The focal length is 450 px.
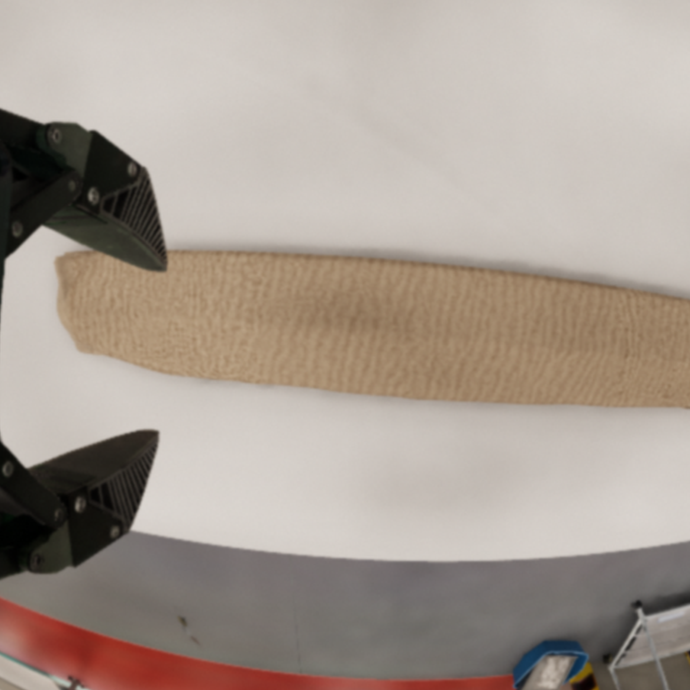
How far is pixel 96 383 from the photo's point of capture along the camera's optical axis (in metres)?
0.33

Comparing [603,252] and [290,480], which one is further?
[290,480]

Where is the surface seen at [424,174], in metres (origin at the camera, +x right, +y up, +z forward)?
(0.050, 0.108, 0.269)

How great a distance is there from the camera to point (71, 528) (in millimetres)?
105

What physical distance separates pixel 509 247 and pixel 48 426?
41.0 cm

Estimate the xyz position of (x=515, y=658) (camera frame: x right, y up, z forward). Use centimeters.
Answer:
(72.8, -130.6, 147.3)

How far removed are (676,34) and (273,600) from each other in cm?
176.0

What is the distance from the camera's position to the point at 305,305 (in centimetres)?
27.6

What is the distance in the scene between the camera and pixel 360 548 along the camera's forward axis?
1.149 ft

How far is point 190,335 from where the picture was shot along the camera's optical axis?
0.936 ft

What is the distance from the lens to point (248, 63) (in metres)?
0.26

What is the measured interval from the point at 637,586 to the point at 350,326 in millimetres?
1816

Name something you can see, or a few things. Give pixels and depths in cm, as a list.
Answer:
- grey tray (538,667): 139.1 cm
- long brown towel strip (493,337): 26.9 cm
- rack (650,639): 116.6 cm

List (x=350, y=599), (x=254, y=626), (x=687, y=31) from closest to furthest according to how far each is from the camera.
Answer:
(x=687, y=31) < (x=350, y=599) < (x=254, y=626)

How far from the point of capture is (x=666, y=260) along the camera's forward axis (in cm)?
26.6

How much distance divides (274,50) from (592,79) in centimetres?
21.5

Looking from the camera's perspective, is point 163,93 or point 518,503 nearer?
point 163,93

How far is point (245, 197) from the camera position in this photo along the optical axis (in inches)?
11.08
